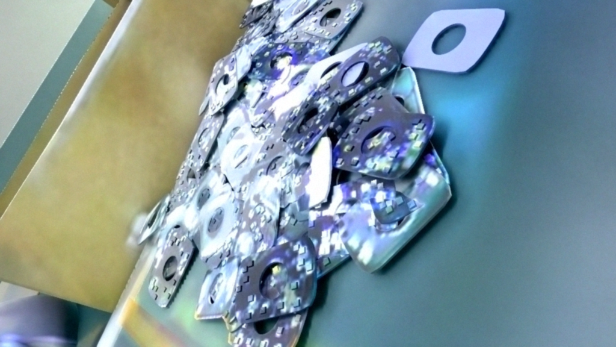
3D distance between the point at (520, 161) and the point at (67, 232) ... 39.5cm
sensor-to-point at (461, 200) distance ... 19.0cm
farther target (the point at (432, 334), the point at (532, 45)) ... the point at (532, 45)
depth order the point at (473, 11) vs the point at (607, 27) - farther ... the point at (473, 11)
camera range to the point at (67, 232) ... 39.8cm
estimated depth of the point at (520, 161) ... 17.9cm
